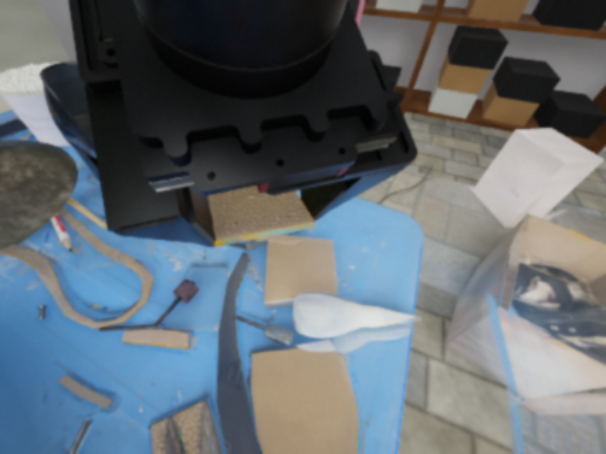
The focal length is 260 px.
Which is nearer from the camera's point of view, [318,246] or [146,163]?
[146,163]

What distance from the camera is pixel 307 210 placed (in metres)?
0.161

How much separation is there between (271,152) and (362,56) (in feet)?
0.144

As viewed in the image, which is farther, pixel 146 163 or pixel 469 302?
pixel 469 302

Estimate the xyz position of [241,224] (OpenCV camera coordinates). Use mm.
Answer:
(-37, -1, 151)

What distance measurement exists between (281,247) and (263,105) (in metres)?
0.179

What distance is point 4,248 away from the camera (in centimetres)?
22.1

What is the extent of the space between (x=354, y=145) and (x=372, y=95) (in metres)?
0.016

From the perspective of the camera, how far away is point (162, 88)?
0.068 m

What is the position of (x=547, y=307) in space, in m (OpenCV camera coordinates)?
(0.552, 0.183, 0.633)

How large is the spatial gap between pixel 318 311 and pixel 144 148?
0.154 m

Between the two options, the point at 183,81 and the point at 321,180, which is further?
the point at 321,180

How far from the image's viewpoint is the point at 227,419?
0.511 feet

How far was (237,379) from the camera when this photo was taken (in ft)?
0.559

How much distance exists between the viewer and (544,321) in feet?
1.955

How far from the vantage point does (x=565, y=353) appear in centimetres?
53.7

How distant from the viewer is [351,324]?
18.8 centimetres
